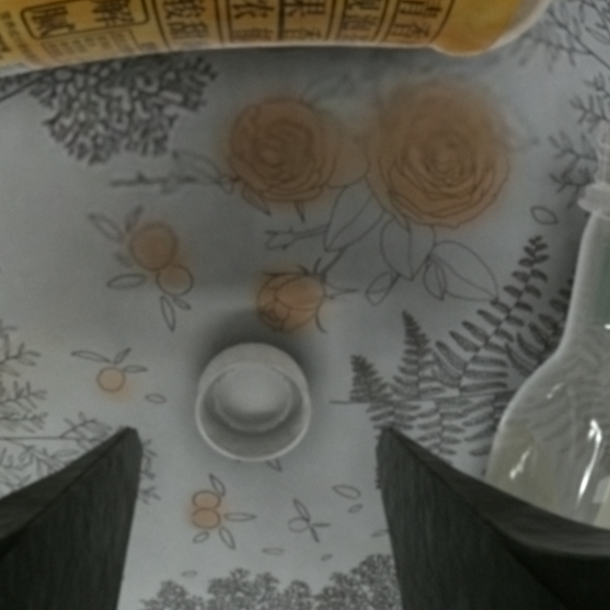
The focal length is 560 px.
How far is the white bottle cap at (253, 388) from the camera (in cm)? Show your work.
Real span ≈ 3.4 cm
Edge pixels: (253, 344), (253, 460)
Span in the image = 460 - 344 = 116 px
Distance = focal length × real span / span in the image = 560 × 3.4 / 116 = 16.4 cm
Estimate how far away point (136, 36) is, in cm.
8.9
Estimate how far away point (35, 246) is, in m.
0.15
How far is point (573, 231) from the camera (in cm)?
14.9
